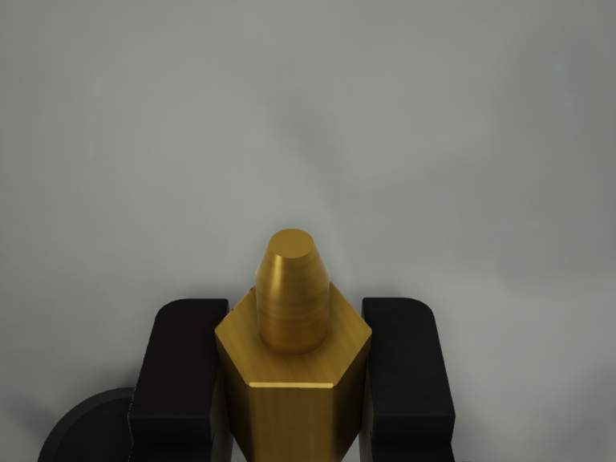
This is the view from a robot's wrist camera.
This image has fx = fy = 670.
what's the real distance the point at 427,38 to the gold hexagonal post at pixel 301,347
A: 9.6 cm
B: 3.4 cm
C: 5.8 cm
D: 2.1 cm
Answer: B
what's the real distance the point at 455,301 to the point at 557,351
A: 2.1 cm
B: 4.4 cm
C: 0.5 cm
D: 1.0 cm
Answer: A
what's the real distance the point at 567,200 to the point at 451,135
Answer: 1.9 cm
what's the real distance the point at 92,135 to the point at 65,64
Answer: 0.9 cm
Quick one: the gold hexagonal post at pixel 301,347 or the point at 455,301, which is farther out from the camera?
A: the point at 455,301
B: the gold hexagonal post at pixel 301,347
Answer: A
